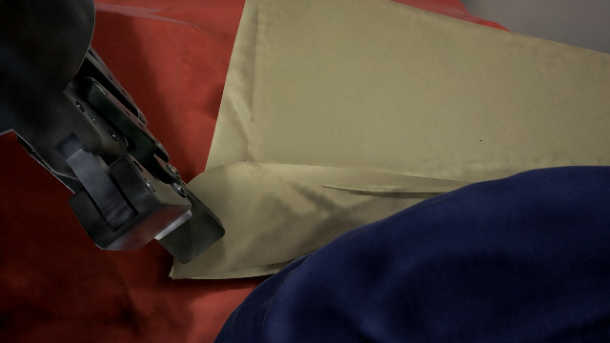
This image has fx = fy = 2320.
Has the spot at pixel 290,248 got more than 84 inches of space between it and the camera? Yes or no? no
Please tell me the depth of the spot at pixel 591,251 as seen from the camera. Round it. Say it as you would aloud. thirty-four inches
How far does the spot at pixel 591,251 sit from the spot at pixel 300,321? Round it. Say it as you would aloud. four inches
Checking: how far is the spot at pixel 172,6 from the spot at pixel 143,224? Round it. Say it as you would aloud. thirteen inches
Is the spot at pixel 172,6 out past 70 inches from the camera? Yes or no? no
